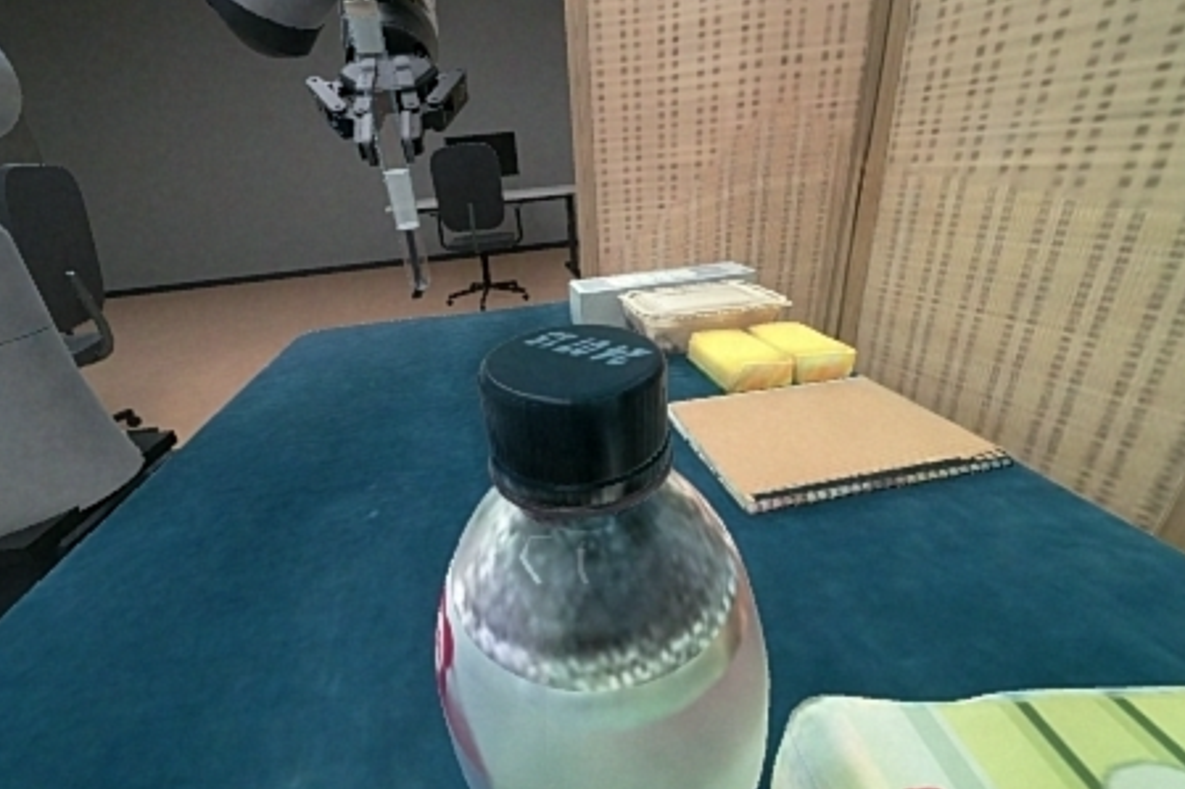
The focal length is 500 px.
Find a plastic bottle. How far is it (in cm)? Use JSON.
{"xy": [550, 655], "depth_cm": 7.3}
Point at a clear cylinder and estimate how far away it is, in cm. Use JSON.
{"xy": [405, 193], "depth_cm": 39.6}
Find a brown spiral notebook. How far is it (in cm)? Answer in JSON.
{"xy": [761, 441], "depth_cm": 40.6}
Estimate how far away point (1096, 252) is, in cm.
59.5
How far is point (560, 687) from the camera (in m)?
0.07
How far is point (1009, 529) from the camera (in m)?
0.31
